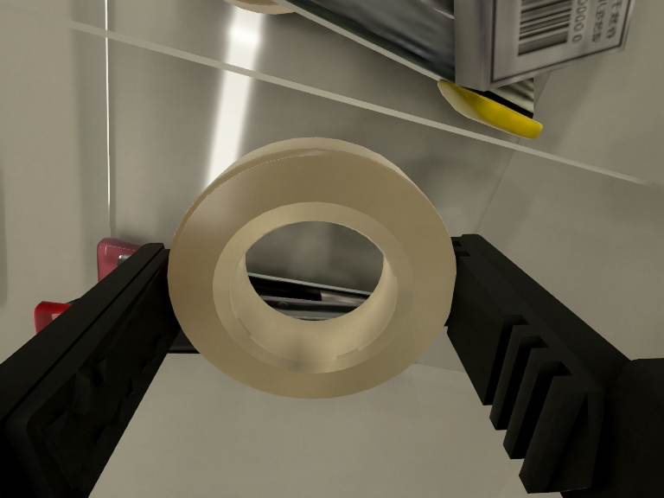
The image puts the tape roll located at x=338, y=366 at a depth of three inches.
Ranking the surface at x=377, y=294 and the surface at x=546, y=344 by depth, the farther comes out as the surface at x=377, y=294.
The distance between the lens and the surface at x=441, y=81 is three inches.
In terms of distance to the camera, between the surface at x=453, y=22 and the surface at x=31, y=447 the larger belongs to the surface at x=453, y=22.
Checking the surface at x=137, y=257 against the surface at x=340, y=315, the one with less depth is the surface at x=137, y=257.
